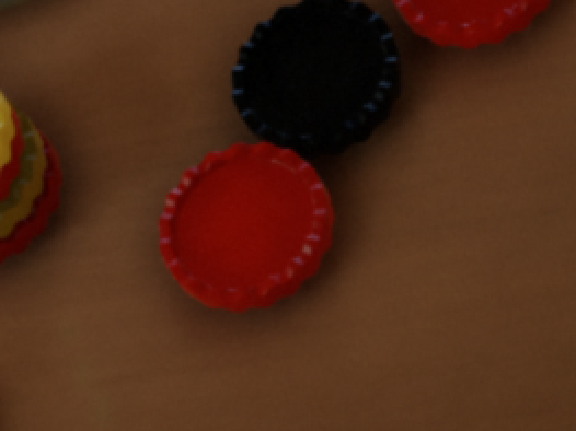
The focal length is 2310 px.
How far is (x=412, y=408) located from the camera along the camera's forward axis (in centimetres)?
40.0

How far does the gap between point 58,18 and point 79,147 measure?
0.103ft

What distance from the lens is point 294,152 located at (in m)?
0.424

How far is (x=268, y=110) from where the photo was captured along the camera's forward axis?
432mm

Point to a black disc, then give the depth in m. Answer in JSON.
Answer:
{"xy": [349, 71], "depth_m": 0.430}

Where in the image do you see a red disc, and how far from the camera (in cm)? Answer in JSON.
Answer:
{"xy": [261, 235], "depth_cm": 42.0}

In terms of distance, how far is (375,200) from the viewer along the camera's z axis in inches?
16.57

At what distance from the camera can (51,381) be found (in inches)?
16.72

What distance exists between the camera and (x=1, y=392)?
427 mm

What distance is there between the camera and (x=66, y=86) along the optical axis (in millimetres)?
454

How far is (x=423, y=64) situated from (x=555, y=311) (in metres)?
0.058

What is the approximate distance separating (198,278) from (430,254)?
42 millimetres

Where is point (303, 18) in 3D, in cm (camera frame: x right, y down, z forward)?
(0.3, -3.7, 43.9)

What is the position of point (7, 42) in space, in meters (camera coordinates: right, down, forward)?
(-0.056, -0.035, 0.464)

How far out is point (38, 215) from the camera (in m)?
0.436
